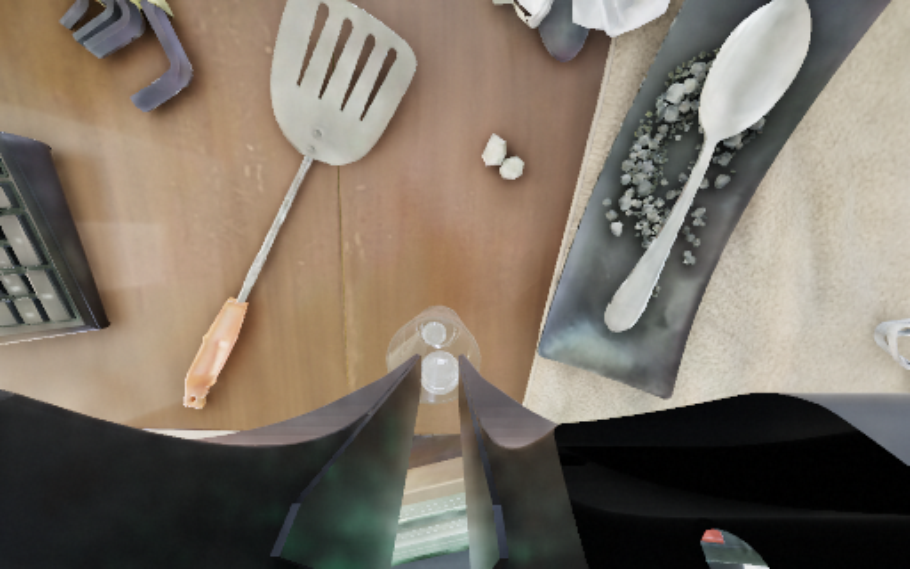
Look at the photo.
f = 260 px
Euclidean distance, fingertips → the spoon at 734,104?
0.232 m.
Euclidean distance, fingertips → the spatula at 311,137?
0.171 m.
Euclidean distance, fingertips → the white vr controller?
0.339 m.
Euclidean distance, fingertips → the dark tray at 582,301?
0.118 m.
